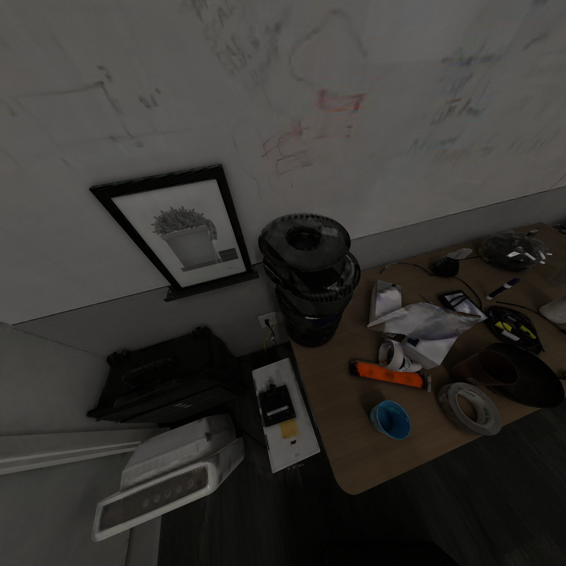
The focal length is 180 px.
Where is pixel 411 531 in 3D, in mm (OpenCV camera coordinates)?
(592, 1147, 813)

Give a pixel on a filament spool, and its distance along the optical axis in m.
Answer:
(298, 256), 0.352 m

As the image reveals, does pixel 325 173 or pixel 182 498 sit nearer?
pixel 325 173

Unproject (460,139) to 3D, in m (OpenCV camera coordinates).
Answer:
(0.509, -0.413, 0.507)

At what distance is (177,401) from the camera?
799mm

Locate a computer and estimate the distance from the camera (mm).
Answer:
(292,444), 738 mm

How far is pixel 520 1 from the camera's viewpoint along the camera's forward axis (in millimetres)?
332

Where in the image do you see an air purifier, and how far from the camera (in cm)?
(205, 453), 69.6 cm

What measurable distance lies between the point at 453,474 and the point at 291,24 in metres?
1.765

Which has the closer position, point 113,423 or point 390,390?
point 390,390

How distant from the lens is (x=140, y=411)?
77.1 cm

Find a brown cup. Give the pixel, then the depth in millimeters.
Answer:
(497,364), 481 millimeters

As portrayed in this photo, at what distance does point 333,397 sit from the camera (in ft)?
1.787

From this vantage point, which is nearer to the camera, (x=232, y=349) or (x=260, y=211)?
(x=260, y=211)

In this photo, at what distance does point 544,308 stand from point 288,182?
1.033 meters

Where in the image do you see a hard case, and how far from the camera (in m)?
(206, 384), 0.778 m

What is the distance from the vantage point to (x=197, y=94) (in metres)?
0.307

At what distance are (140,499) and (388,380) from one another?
93.2cm

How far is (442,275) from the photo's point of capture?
0.779 meters

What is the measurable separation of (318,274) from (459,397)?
586 mm

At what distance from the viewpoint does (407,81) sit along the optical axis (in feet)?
1.228

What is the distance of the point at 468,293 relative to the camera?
0.734 m
